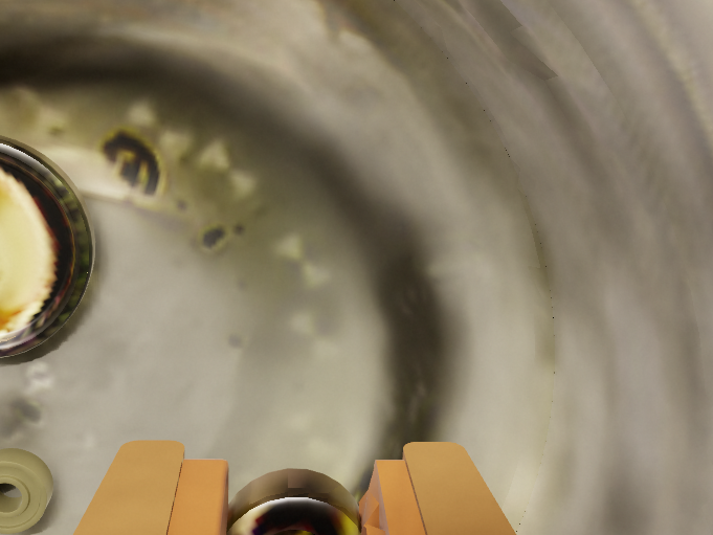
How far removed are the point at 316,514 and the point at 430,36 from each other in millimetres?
51

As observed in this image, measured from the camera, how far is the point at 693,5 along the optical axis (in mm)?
62

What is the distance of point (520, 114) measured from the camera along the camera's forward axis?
0.085 meters

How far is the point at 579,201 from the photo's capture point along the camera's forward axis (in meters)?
0.084

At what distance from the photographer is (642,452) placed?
0.283 ft

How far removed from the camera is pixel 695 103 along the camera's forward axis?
6.4cm

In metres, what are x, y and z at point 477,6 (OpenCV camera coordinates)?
(0.010, -0.022, 0.075)

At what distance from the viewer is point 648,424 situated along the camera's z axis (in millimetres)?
85

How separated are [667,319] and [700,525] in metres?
0.018

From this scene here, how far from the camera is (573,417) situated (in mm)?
98

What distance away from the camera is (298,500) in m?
0.059

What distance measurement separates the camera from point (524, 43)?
0.243 ft

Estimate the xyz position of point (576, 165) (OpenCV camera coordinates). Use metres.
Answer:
(0.020, -0.009, 0.080)

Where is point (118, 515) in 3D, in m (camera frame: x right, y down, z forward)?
(-0.014, 0.015, 0.052)
